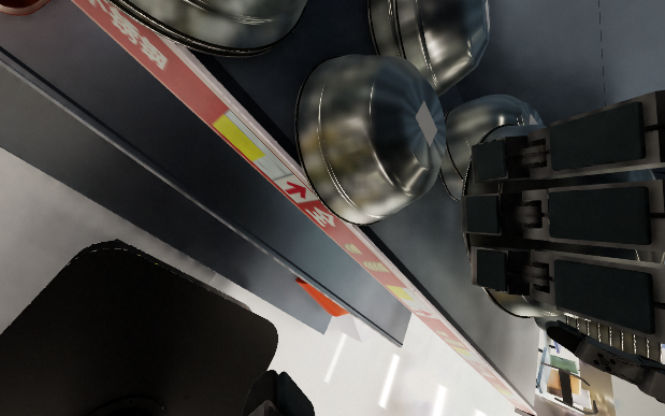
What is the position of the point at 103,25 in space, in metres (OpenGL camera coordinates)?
(-0.136, 0.109, -0.130)

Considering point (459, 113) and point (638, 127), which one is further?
point (459, 113)

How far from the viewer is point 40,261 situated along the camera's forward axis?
642 millimetres

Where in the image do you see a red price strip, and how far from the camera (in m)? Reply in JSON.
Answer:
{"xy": [155, 59], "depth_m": 0.139}

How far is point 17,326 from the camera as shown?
1.274ft

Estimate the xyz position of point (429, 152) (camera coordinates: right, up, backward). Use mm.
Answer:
(72, 44, -194)

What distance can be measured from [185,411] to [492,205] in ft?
2.58

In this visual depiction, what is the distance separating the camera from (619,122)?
0.11m

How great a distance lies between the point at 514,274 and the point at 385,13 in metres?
0.25

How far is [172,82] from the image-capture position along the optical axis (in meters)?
0.15

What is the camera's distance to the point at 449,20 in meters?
0.23

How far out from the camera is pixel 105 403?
1.539ft

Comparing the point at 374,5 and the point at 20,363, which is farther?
the point at 20,363

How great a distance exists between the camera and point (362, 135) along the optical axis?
165 mm

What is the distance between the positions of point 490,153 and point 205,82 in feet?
0.58

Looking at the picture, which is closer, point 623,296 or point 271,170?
point 623,296

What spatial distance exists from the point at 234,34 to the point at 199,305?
25.29 inches

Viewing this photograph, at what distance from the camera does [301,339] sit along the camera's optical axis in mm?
1289
